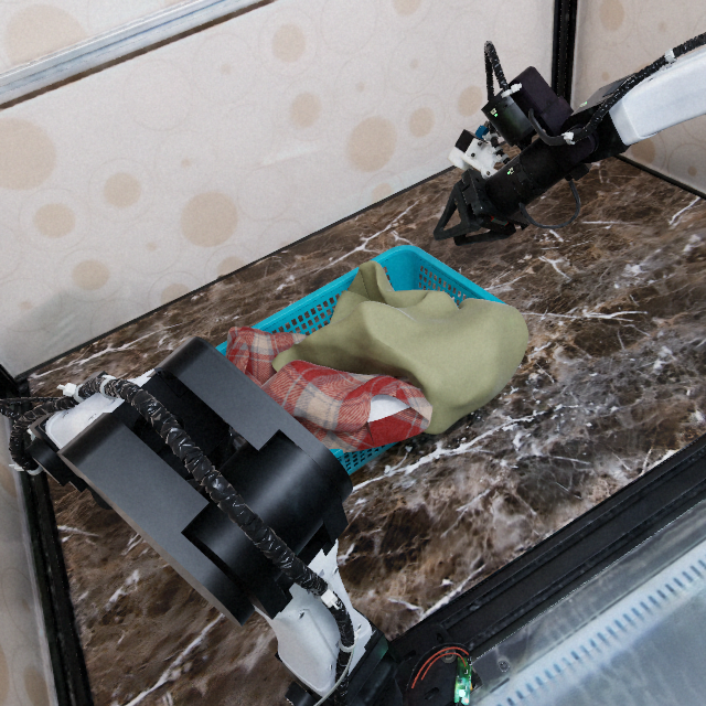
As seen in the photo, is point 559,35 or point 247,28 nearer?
point 247,28

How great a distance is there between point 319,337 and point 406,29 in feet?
2.10

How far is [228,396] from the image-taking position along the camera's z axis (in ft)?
1.07

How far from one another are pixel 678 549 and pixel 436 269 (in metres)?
0.46

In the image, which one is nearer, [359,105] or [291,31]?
[291,31]

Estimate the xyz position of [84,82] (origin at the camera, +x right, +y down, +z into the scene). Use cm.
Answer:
(-38.1, -38.4, 88.6)

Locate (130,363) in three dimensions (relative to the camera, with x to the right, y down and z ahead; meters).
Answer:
(-0.364, 0.017, 1.023)

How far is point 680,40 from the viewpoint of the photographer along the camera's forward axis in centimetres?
102.5

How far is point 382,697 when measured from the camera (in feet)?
1.77

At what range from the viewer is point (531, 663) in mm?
600

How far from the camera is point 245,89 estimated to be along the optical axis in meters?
1.00

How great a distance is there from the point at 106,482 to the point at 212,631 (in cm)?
46.4

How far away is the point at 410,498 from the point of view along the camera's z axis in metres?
0.75

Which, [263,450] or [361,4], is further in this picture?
[361,4]

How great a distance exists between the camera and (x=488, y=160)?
0.82 m

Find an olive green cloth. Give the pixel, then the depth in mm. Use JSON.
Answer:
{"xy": [460, 344], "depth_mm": 694}

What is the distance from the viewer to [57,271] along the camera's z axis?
40.24 inches

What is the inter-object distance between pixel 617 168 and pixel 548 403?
0.56 meters
